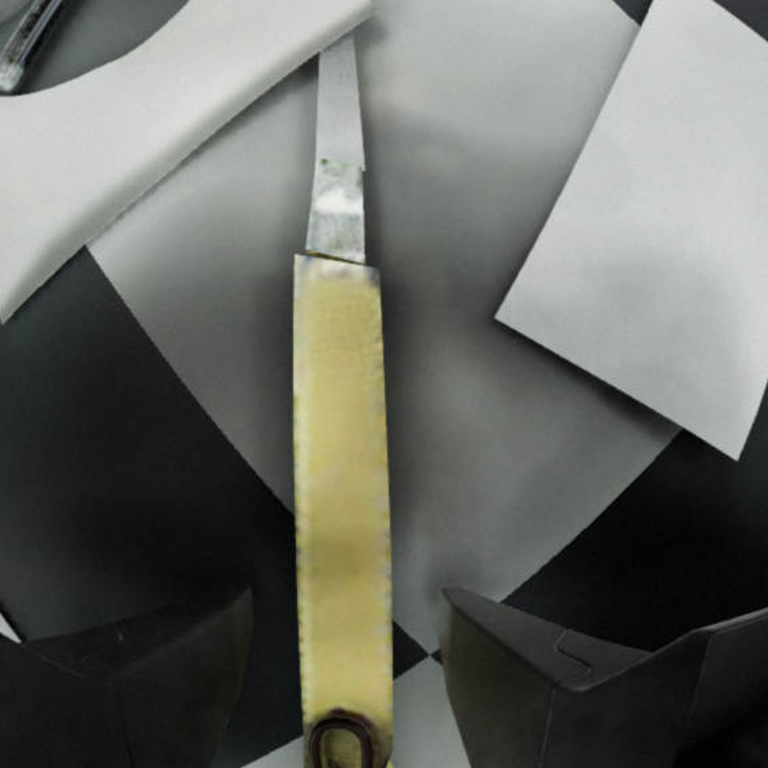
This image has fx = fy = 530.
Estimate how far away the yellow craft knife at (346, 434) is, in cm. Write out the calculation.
Actual size ~ 1.6 cm
Opposite edges: (293, 436), (386, 433)
Apparent size = sqrt((386 - 293)**2 + (436 - 433)**2) = 93 px
Depth = focal length * actual size / apparent size = 530 * 1.6 / 93 = 9.1 cm
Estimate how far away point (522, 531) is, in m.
0.100
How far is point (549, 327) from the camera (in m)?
0.101
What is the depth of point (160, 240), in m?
0.105
